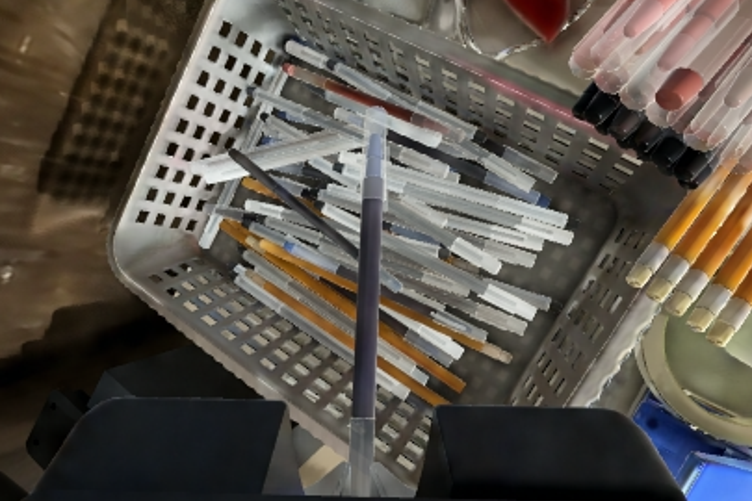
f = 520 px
fingertip closer (the yellow pencil located at (x=702, y=223) or the pen located at (x=426, y=175)):
The yellow pencil.
wrist-cam vertical offset from the gripper axis to the gray basket located at (x=650, y=190):
Up 0.038 m.
depth to the white pen located at (x=472, y=253):
0.305 m.
the gray basket located at (x=650, y=190) offset from fingertips along pointing direction:
0.138 m.
the white pen located at (x=472, y=253) lateral side vs the fingertips:
Right.
